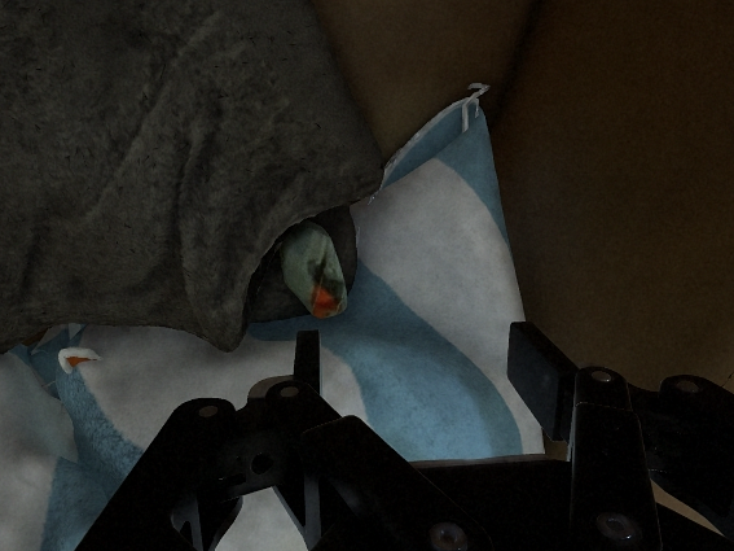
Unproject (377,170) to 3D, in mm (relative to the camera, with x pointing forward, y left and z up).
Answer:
(320, -7, 68)

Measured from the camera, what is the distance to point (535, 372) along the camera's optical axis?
0.15 meters

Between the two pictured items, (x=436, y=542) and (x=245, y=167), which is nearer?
(x=436, y=542)

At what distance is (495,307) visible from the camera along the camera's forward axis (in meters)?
0.28

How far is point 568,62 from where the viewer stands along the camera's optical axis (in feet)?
0.98

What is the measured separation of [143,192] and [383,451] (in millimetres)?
215

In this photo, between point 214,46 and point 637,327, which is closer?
point 637,327

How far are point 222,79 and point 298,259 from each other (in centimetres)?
11.0

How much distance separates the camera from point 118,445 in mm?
266

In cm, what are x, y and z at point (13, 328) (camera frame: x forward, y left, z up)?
(30.3, 21.8, -3.3)

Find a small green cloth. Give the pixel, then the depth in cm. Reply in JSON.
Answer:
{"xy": [304, 263], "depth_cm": 30.6}

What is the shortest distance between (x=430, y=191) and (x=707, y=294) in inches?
6.58

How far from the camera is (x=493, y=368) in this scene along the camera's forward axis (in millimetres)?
281

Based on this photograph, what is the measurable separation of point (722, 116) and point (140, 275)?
28.4 cm

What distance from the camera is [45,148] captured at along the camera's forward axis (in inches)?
9.94

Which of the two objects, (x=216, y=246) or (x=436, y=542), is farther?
(x=216, y=246)

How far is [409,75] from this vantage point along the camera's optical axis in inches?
13.73

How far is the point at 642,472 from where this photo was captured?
0.09m
